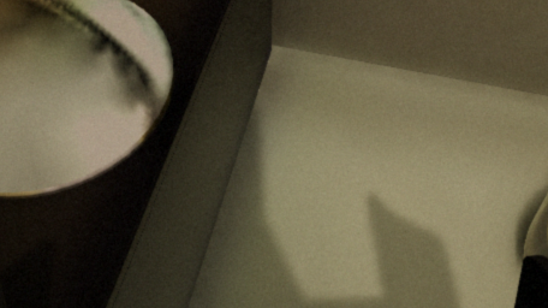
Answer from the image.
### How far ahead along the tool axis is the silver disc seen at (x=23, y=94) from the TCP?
6.8 cm

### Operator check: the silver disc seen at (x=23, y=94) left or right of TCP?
left

